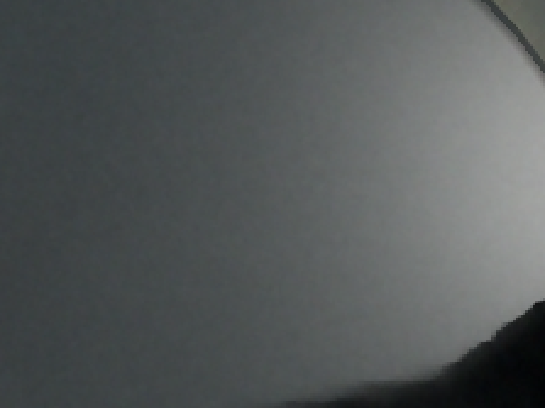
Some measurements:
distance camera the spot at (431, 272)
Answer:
Looks like 7.3 cm.
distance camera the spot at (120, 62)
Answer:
Looks like 7.0 cm.
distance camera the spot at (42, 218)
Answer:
Looks like 7.2 cm.
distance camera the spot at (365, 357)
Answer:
Looks like 7.4 cm.
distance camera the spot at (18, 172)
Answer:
Looks like 7.2 cm.
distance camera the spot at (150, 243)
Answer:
Looks like 7.2 cm.
